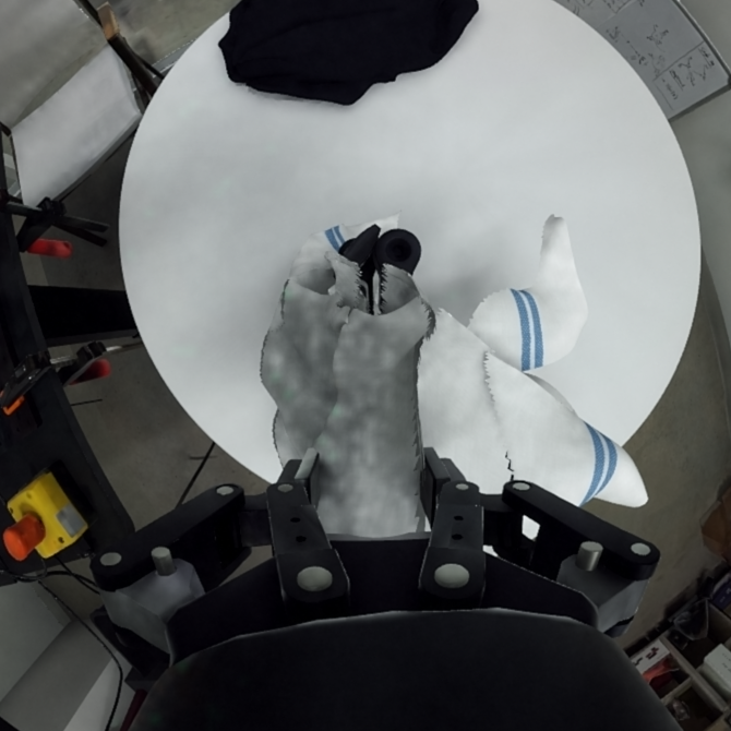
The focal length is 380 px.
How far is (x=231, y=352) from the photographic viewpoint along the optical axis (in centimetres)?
44.6

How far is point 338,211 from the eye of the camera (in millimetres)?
428

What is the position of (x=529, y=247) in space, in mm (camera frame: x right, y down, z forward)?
(208, -148, 437)

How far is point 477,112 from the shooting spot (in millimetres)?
414

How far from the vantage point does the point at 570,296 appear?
0.866ft

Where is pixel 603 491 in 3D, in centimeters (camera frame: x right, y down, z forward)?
(17.4, 9.4, 23.3)

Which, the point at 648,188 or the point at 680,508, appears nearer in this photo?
the point at 648,188

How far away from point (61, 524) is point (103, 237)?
3.997 ft

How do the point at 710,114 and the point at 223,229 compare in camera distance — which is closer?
the point at 223,229

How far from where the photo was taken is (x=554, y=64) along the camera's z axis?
0.402m

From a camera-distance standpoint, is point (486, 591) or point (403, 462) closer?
point (486, 591)

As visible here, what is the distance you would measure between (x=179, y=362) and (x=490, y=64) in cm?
59.3

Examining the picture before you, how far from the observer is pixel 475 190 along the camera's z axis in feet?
1.403

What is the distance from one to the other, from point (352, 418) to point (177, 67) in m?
0.591

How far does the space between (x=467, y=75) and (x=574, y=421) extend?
1.532 feet

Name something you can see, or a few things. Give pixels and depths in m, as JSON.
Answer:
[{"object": "emergency stop button", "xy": [36, 510], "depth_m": 0.263}, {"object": "black garment", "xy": [301, 43], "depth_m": 0.335}, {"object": "armchair", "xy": [80, 150], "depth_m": 0.667}]

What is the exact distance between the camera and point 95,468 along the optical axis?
323mm

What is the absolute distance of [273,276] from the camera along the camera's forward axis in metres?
0.436
